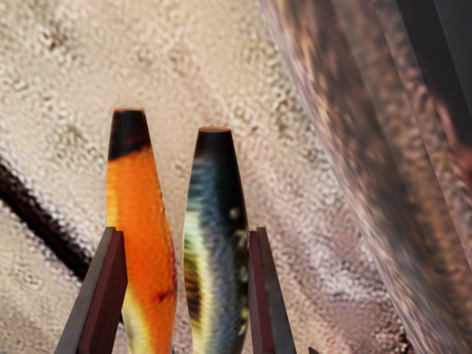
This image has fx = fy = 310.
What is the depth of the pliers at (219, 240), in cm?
11.6
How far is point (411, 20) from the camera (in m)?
0.08
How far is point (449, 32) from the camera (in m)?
0.07
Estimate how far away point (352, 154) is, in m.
0.11
